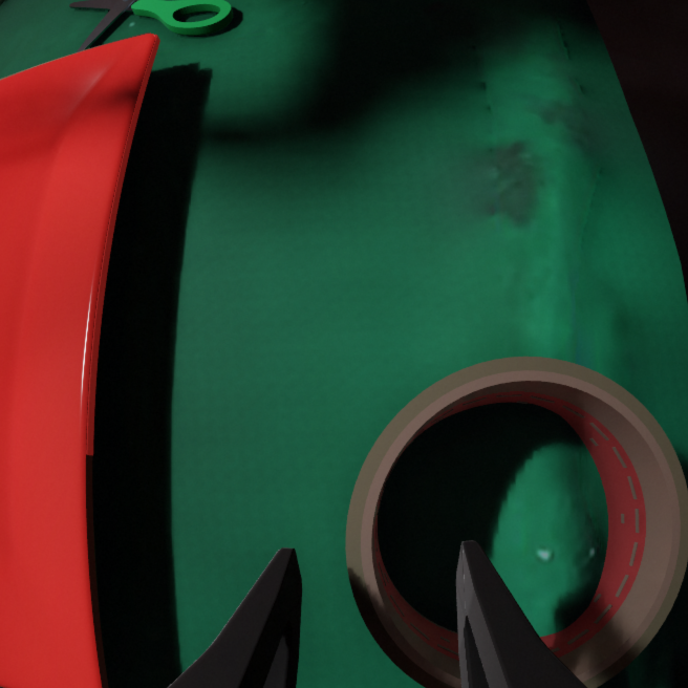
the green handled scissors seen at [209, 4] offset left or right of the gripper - Left 9 centimetres
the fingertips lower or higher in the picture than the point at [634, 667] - Higher
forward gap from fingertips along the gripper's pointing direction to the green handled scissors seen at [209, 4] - 20 centimetres
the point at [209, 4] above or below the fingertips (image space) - Above
